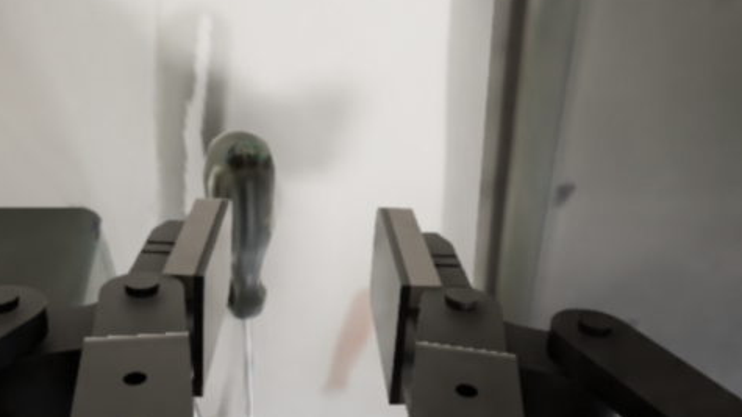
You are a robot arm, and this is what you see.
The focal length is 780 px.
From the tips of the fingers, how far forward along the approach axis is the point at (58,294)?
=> ~3.8 centimeters
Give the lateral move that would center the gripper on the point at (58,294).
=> left 6.2 centimeters
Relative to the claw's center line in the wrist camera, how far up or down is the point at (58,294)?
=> down 2.7 centimeters
